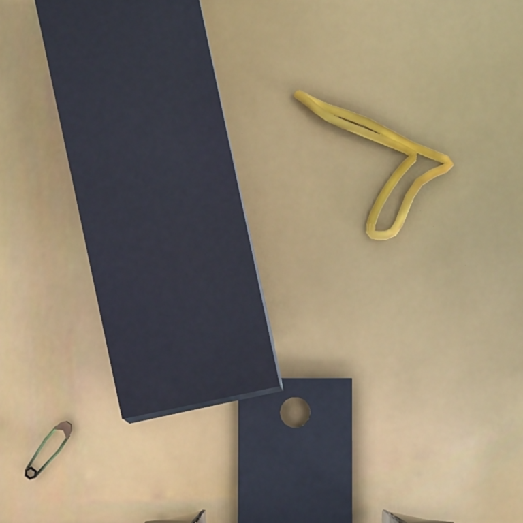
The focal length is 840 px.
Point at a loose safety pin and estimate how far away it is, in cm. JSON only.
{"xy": [62, 425], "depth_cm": 23.2}
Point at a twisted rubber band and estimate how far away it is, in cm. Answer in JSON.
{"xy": [385, 137], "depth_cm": 22.9}
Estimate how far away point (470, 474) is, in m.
0.23
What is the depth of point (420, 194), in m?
0.23
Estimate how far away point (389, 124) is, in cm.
23.4
